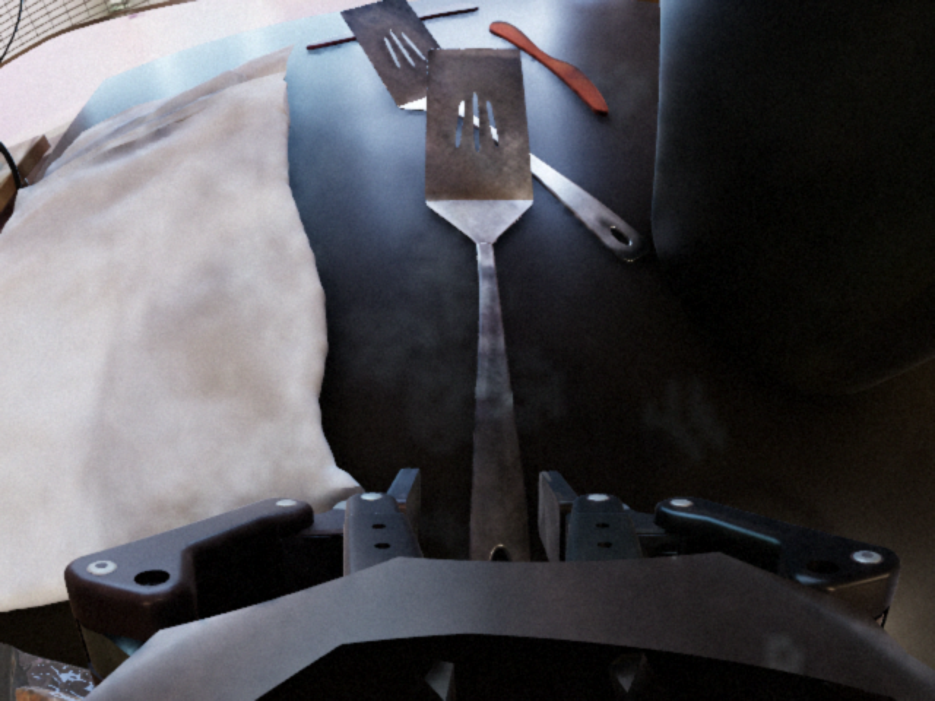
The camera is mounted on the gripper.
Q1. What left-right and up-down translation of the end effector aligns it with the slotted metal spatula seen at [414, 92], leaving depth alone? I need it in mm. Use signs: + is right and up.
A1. -40, 225

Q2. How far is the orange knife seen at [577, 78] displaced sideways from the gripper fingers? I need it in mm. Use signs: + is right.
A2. 76

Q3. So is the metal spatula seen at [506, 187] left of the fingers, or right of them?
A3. right

